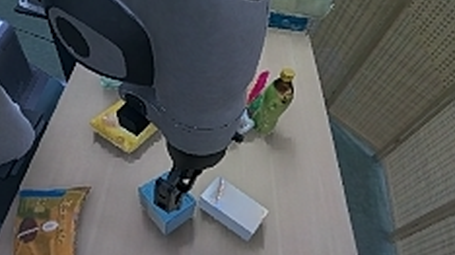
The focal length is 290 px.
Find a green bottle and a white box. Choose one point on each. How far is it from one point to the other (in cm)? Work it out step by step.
Green bottle: pixel (284, 90), depth ≈ 65.2 cm
White box: pixel (234, 209), depth ≈ 58.2 cm
Offset across the image ≈ 27.5 cm
Depth offset = 65.2 - 58.2 = 7.0 cm
Straight-line distance = √(offset across the image² + depth offset²) = √(27.5² + 7.0²) = 28.4 cm
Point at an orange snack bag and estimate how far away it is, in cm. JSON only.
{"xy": [43, 252], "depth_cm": 48.5}
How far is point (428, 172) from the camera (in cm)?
142.6
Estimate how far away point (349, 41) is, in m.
1.562
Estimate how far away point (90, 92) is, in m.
0.714
